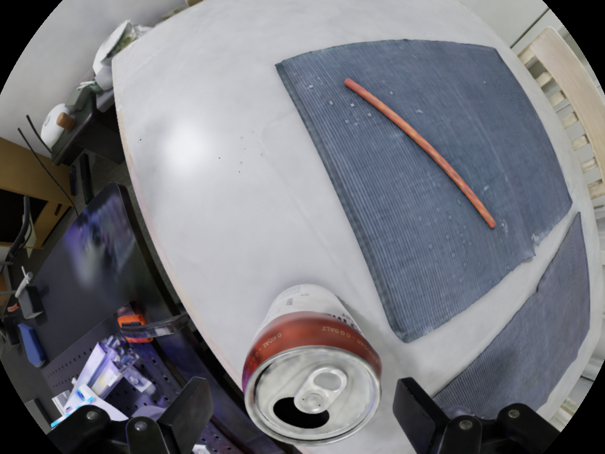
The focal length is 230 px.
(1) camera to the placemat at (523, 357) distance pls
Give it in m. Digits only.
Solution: 0.179
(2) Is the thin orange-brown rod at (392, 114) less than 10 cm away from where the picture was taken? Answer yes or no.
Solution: No.
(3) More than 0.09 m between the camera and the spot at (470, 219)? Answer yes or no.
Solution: Yes.
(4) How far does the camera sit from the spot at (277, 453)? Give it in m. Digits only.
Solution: 0.193
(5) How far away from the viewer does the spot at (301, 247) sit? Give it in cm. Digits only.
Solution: 19.7
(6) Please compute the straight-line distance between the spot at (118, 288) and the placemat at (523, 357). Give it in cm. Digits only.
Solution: 56.7
